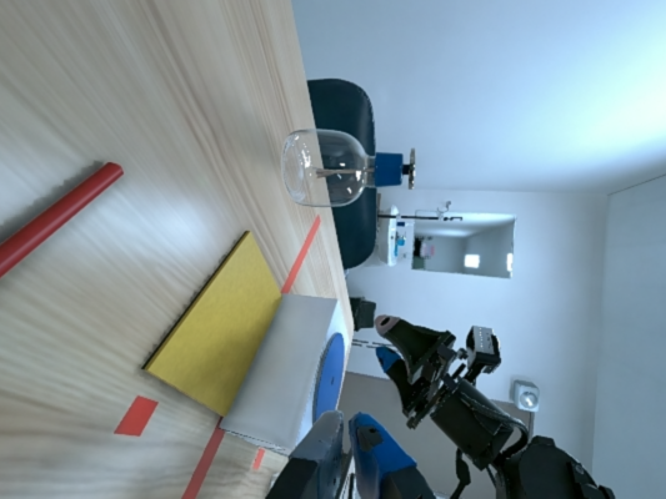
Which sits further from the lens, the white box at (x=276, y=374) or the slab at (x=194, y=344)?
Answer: white box
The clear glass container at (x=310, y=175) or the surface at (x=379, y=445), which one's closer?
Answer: surface at (x=379, y=445)
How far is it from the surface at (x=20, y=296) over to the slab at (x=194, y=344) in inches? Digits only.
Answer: 4.1
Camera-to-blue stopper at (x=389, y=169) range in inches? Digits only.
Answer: 11.5
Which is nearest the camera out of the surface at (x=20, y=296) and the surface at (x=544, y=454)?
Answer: surface at (x=20, y=296)
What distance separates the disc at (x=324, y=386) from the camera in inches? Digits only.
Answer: 10.9
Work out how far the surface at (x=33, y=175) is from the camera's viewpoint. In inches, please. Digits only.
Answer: 4.6
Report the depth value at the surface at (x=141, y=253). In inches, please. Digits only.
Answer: 6.5
